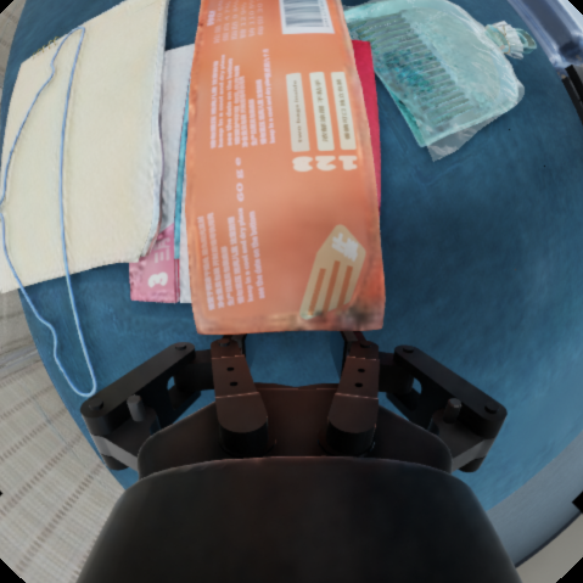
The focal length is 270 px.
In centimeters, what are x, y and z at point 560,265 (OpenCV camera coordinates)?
(28.4, -2.5, 19.0)

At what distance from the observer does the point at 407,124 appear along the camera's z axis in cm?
17.2

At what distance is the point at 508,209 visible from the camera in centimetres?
18.2

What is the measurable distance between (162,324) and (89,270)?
8.2 centimetres

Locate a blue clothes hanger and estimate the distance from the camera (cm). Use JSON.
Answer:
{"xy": [73, 304], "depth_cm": 17.8}

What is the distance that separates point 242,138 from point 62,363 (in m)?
0.263

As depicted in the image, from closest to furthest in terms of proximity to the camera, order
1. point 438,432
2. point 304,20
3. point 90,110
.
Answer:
point 438,432 → point 304,20 → point 90,110

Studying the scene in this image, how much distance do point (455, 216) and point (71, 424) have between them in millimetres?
658

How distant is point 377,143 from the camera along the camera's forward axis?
162 millimetres

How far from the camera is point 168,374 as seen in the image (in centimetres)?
9.2

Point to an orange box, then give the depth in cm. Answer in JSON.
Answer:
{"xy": [301, 102], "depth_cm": 10.7}

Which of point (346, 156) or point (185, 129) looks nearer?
point (346, 156)

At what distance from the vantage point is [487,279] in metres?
0.190

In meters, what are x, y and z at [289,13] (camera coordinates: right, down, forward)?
(-0.001, -0.160, 0.100)

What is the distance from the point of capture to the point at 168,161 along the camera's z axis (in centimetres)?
16.2

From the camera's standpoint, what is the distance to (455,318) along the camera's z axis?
0.195 m

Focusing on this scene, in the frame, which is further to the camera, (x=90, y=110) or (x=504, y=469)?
(x=504, y=469)

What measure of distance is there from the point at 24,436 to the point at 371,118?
64.0 centimetres

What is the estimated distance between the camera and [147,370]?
89 millimetres
